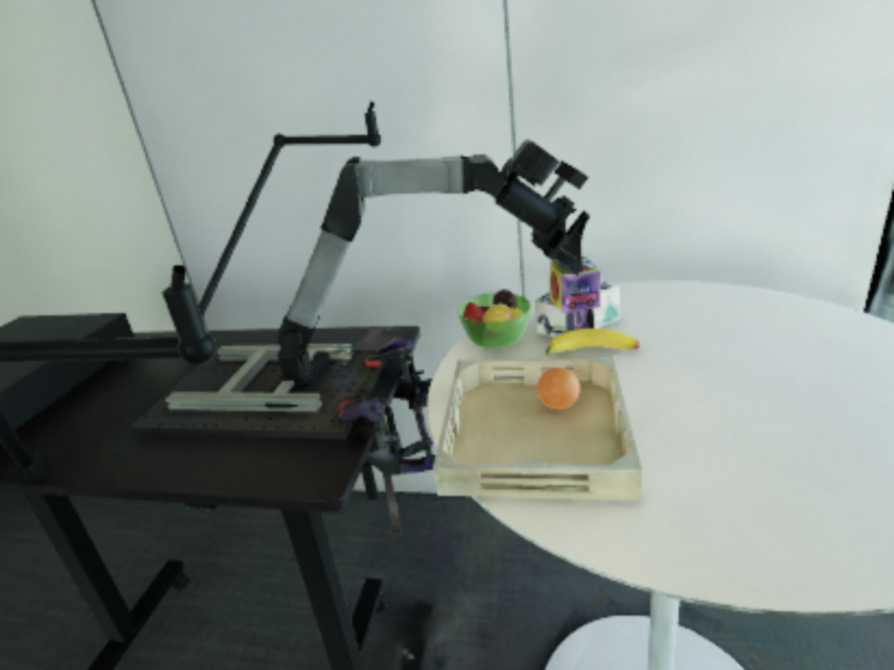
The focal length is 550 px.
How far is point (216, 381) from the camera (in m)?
1.219
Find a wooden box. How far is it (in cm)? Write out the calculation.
Position in the image: (594, 457)
Edge pixels: (441, 428), (630, 428)
Size in the image = 630 - 441 = 189 px
Physical size ≈ 28.0 cm
Depth = focal length * physical size / size in the image = 550 * 28.0 / 189 = 81.5 cm
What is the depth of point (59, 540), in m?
1.548
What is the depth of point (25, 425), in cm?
118.2
